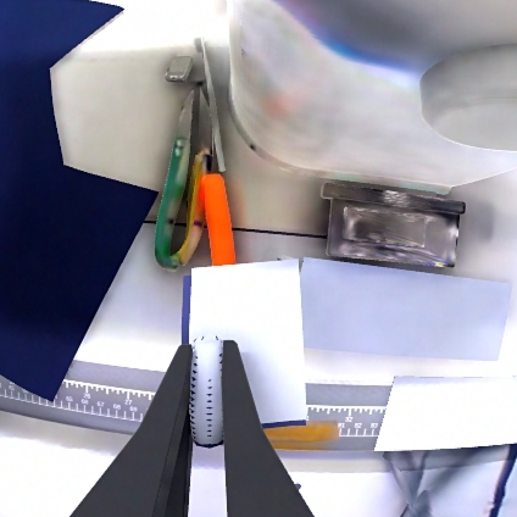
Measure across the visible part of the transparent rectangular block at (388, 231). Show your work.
Real span ≈ 3.7 cm
Endpoints: (385, 260), (394, 191)
Span in the image = √((394 − 385)² + (260 − 191)²) = 70 px
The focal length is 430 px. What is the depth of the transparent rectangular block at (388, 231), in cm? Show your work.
Distance from the camera = focal length × real span / span in the image = 430 × 3.7 / 70 = 22.7 cm
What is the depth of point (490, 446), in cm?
44.9
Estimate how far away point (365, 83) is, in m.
0.109
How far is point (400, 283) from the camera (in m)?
0.228
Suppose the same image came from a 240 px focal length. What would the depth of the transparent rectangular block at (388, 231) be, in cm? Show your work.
Distance from the camera = focal length × real span / span in the image = 240 × 3.7 / 70 = 12.7 cm
